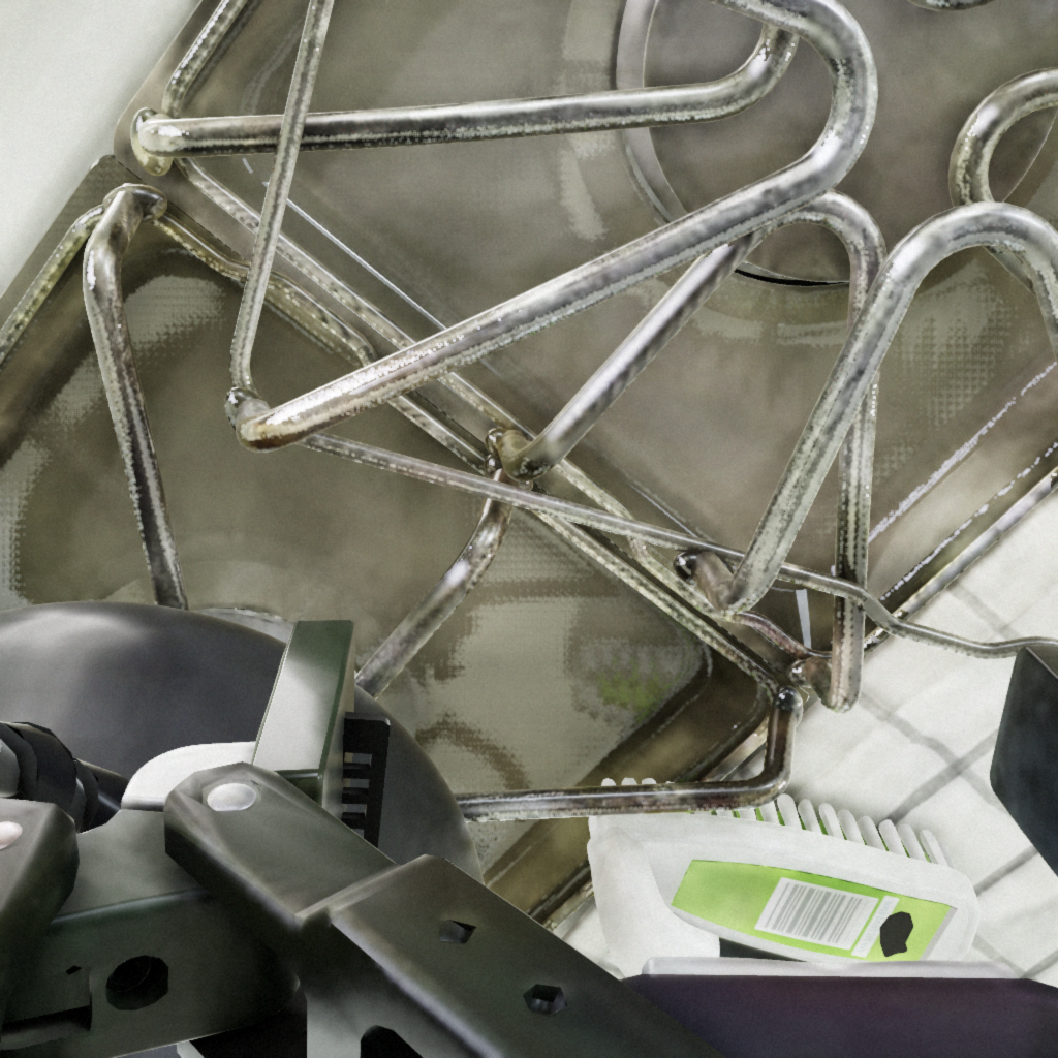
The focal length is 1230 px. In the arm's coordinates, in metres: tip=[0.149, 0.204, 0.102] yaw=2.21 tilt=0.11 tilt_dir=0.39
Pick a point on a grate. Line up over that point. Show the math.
Grate: pixel (847, 71)
Spot straight below the gripper: (607, 409)
Error right in the image ≈ 0.027 m
Error up in the image ≈ 0.072 m
Image right, in the arm's axes = (cos(yaw), sin(yaw)) = (cos(2.21), sin(2.21)) = (-0.597, 0.803)
Image up, in the arm's axes = (-sin(yaw), cos(yaw)) = (-0.803, -0.597)
Move = error right * image right + error up * image up = 0.027 * (-0.597, 0.803) + 0.072 * (-0.803, -0.597) = (-0.074, -0.021) m
Goal = tip + move = (0.149, 0.204) + (-0.074, -0.021) = (0.075, 0.183) m
Distance to move = sqrt((-0.074)^2 + (-0.021)^2) = 0.077 m
Lined up before the move (within 0.02 m)? 0.077 >= 0.02, so no
